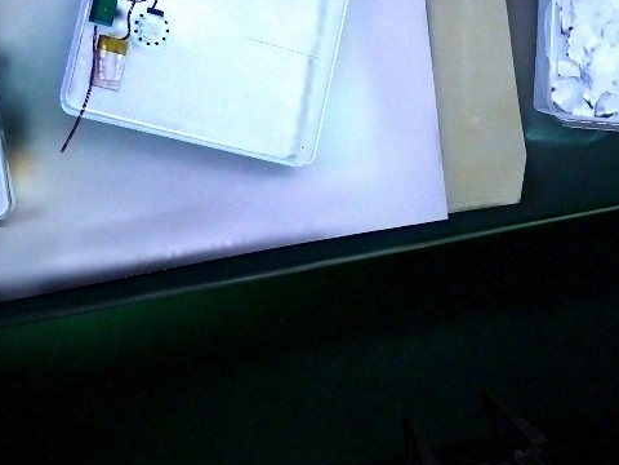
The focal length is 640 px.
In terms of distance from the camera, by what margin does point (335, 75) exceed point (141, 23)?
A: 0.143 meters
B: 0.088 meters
B: 0.088 meters
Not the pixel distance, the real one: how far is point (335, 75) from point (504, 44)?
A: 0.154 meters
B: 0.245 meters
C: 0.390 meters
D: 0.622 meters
A: 0.154 meters
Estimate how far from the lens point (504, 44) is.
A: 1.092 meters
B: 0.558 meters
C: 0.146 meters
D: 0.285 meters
B: 0.558 meters
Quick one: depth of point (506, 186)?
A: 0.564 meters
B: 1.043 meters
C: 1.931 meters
A: 0.564 meters
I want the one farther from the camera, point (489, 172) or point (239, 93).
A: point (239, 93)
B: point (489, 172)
B: point (489, 172)
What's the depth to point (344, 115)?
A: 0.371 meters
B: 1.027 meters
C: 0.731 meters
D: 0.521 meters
D: 0.521 meters
